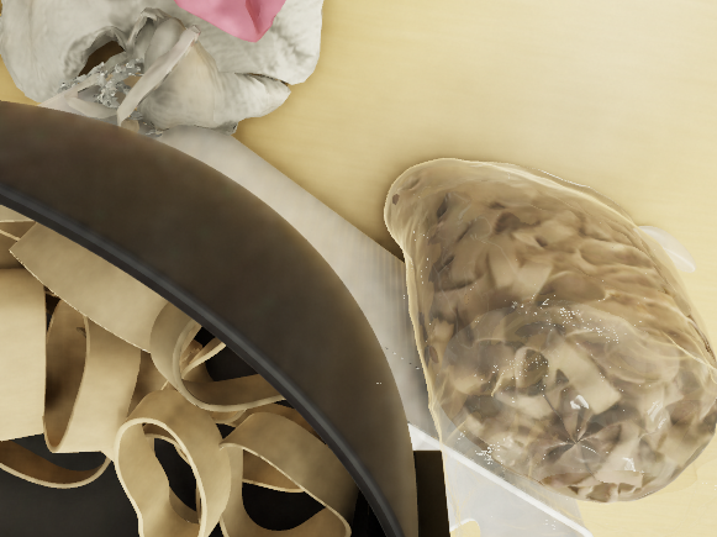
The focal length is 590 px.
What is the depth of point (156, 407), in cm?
14.1
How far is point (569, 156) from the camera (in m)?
0.368
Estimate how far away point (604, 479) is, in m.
0.279
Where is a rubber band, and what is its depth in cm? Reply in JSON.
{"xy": [190, 422], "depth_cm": 14.3}
